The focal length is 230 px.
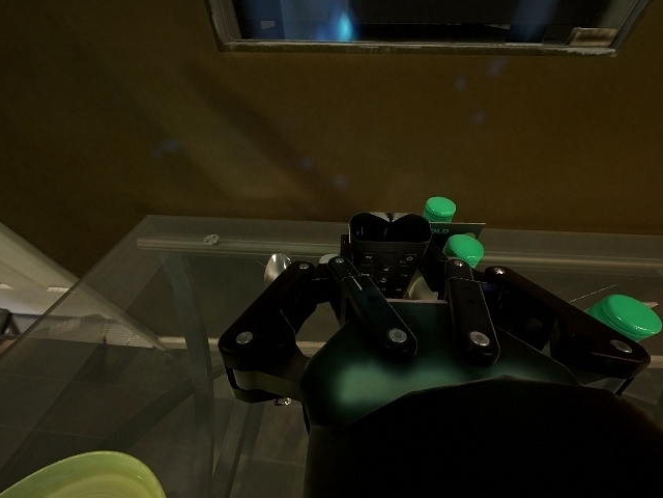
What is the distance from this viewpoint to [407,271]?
0.502 feet

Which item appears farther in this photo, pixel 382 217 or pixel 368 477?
pixel 382 217

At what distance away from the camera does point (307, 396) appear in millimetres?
63

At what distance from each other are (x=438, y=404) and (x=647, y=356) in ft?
0.290

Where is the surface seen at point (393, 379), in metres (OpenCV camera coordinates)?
(0.017, 0.037, 0.063)

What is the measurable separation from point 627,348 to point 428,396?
0.085 meters

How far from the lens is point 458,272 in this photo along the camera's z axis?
110 mm

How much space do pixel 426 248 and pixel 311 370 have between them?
106 mm

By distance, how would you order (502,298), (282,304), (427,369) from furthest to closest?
(502,298)
(282,304)
(427,369)

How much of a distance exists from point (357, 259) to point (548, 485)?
0.128 meters

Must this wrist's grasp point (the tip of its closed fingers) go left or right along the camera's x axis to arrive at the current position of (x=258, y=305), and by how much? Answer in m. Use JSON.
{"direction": "left", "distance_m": 0.066}

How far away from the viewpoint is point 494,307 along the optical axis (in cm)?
11.4

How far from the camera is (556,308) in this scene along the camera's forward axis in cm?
8.6

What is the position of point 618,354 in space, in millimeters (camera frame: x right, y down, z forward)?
(90, 33, 66)

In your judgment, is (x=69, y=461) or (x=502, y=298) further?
(x=69, y=461)

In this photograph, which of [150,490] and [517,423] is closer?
[517,423]

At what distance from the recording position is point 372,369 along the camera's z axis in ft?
0.217

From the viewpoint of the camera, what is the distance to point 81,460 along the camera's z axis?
207 millimetres

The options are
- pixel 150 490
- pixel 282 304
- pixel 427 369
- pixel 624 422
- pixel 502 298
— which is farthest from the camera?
pixel 150 490

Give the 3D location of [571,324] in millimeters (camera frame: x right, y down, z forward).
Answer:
(87, 28, 78)

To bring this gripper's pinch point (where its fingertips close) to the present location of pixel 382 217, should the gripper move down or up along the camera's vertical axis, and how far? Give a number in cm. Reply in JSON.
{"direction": "up", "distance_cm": 1.8}

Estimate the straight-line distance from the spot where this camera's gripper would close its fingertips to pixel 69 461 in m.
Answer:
0.315

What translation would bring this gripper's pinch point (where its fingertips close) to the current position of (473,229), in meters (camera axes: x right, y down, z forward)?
(0.078, -0.013, 0.014)

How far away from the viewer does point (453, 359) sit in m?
0.068

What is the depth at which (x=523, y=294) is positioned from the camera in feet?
0.317

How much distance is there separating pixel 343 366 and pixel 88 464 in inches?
11.62
